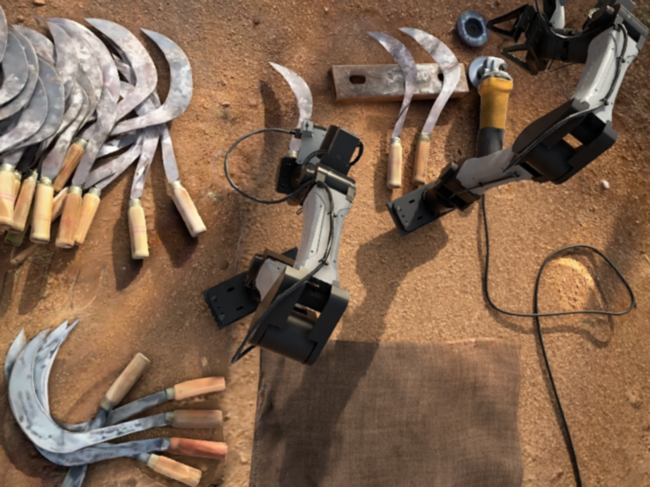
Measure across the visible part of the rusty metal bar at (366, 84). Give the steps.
Real size: about 8.2 cm
Edge pixels: (366, 65), (366, 102)
Size in pixels = 102 - 65 = 37 px
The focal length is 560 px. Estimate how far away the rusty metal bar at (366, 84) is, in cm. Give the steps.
Distance from the camera = focal length * real size / size in pixels = 560 * 8.2 / 37 = 124.1 cm
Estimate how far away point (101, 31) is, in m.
1.134
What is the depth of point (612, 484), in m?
1.357
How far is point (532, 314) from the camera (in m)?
1.333
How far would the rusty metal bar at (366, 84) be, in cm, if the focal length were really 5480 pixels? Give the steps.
Distance from the camera = focal length * real size / size in pixels = 5480 * 8.2 / 37 = 1214.5 cm
